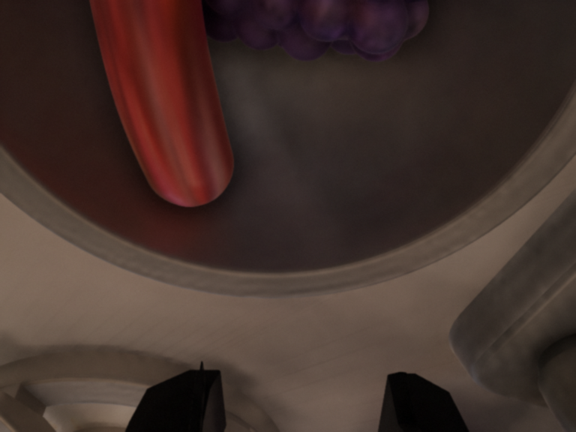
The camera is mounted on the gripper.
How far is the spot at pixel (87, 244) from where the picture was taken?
6.1 in

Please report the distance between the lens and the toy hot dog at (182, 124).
5.6 in

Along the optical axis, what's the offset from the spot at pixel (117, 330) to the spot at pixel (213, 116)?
-1.3 in

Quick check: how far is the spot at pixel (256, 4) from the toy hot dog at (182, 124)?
1.4 in

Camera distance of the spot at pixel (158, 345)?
7.3 in

